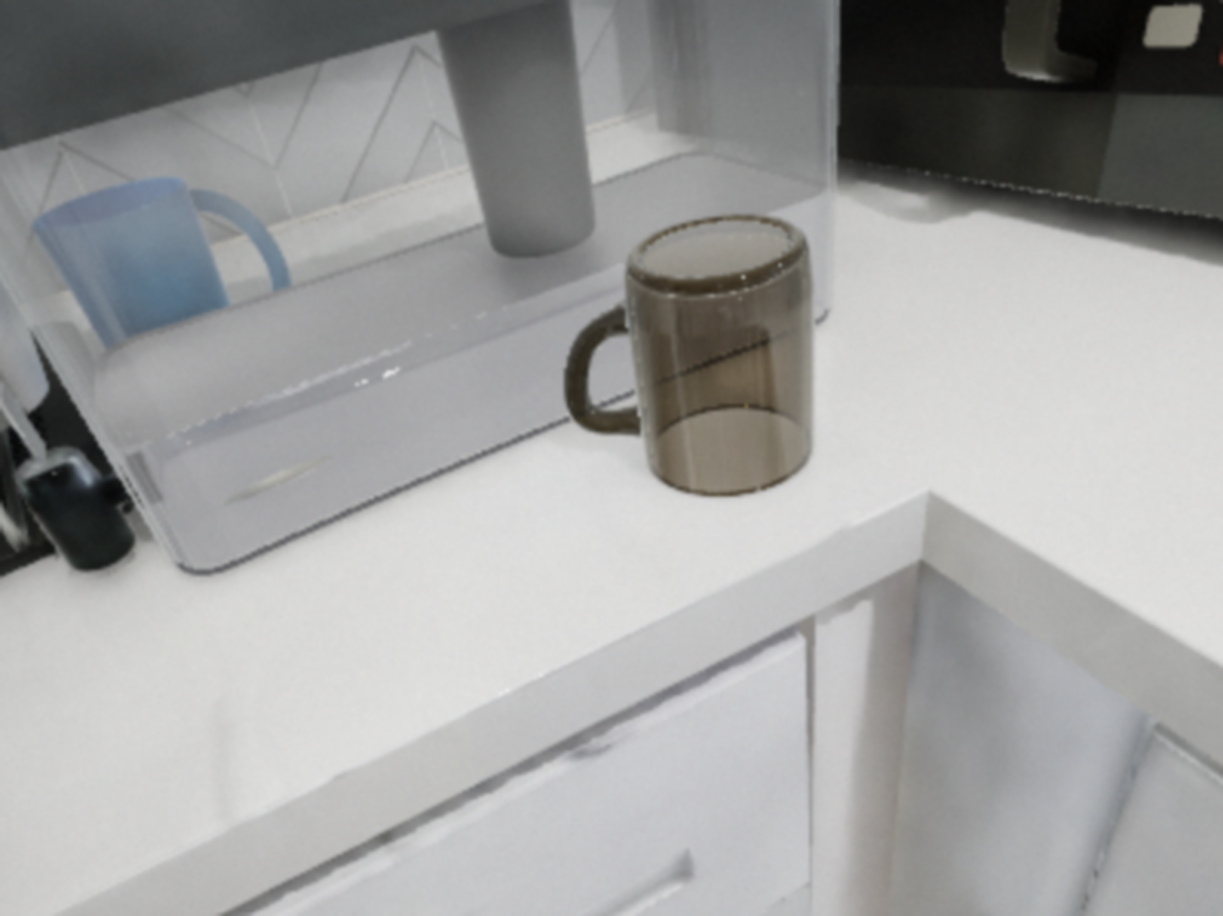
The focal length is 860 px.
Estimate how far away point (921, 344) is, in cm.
41.6
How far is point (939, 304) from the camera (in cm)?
44.4
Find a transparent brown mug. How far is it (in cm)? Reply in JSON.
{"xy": [737, 307], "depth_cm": 29.8}
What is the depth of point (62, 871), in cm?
26.2
